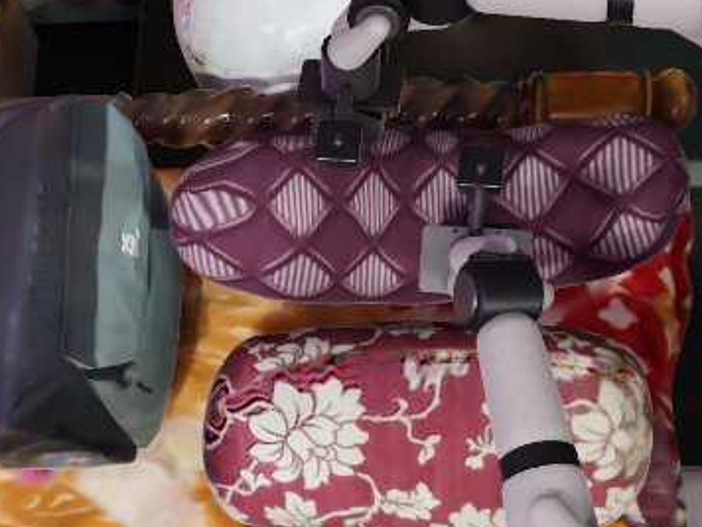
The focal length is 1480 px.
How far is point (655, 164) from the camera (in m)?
1.455
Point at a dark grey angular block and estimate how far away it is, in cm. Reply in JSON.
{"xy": [89, 364], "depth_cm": 157.2}
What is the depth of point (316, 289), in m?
1.553
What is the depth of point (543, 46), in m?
2.337
